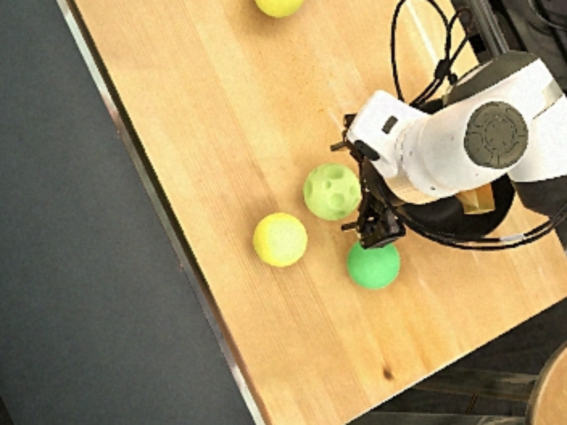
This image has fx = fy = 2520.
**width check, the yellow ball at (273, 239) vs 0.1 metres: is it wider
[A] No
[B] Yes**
[A] No

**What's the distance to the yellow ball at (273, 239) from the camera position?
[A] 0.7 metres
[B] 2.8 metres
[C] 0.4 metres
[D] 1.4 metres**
[B] 2.8 metres

